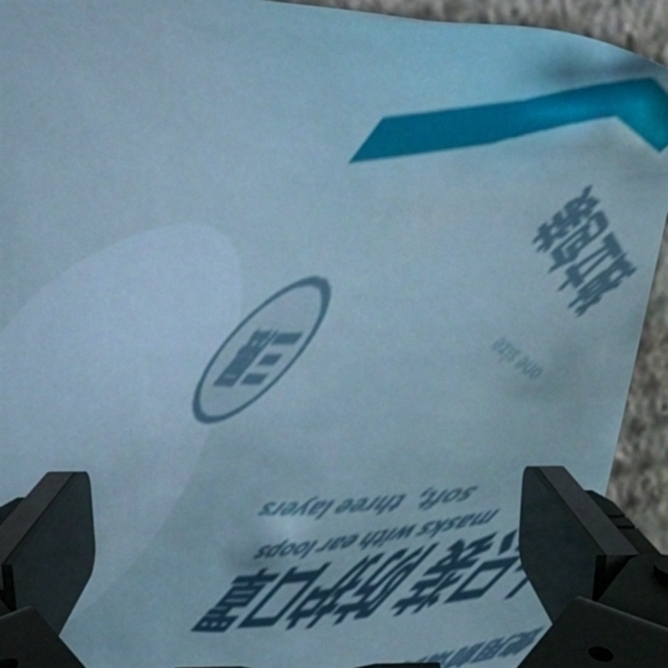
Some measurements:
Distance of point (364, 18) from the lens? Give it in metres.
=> 0.175 metres.
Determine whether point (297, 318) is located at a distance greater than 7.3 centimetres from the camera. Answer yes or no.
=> Yes
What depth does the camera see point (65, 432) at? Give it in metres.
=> Roughly 0.184 metres from the viewpoint.
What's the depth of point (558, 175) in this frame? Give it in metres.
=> Looks like 0.183 metres.
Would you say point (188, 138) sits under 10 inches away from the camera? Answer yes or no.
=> Yes
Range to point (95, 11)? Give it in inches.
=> Roughly 6.8 inches.
